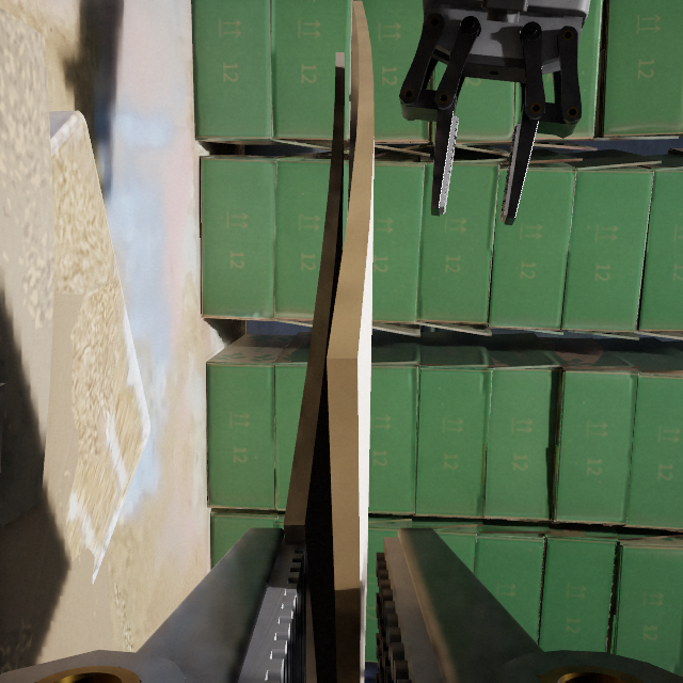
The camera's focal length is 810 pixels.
For the fingers to point straight at the spot at pixel x=520, y=37, how much horizontal and vertical travel is needed?
Answer:
Right by 4.1 inches and up by 8.5 inches.
hmm, the spot at pixel x=37, y=647... left of my hand or right?
Answer:
Left.
Could you work out how far sideways the hand has to go to line up with the spot at pixel x=90, y=445?
Answer:
Left by 5.8 inches.
Can you tell how far the spot at pixel x=37, y=647 is from the camera?
Answer:
About 15.8 inches.
Looking down the gripper's axis, how far ahead of the tips is the spot at pixel x=90, y=445?
Answer:
About 14.4 inches.
